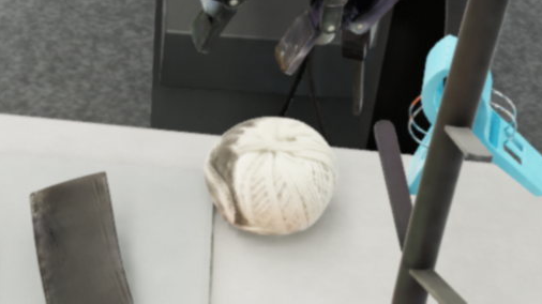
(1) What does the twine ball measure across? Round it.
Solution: ~9 centimeters.
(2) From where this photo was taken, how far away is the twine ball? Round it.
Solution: ~114 centimeters.
